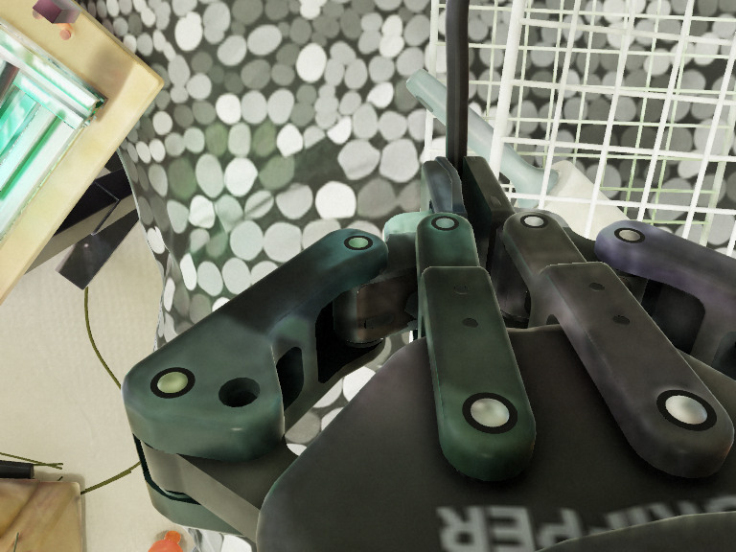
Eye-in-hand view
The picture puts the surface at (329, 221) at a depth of 65.5 centimetres.
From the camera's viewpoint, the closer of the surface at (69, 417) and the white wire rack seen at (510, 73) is the white wire rack seen at (510, 73).
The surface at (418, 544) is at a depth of 6.8 centimetres.
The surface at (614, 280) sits 10.0 centimetres from the camera.
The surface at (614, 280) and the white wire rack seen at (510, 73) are 21.2 centimetres apart.
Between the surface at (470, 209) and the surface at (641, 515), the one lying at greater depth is the surface at (470, 209).
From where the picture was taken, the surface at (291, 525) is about 7.1 centimetres away.
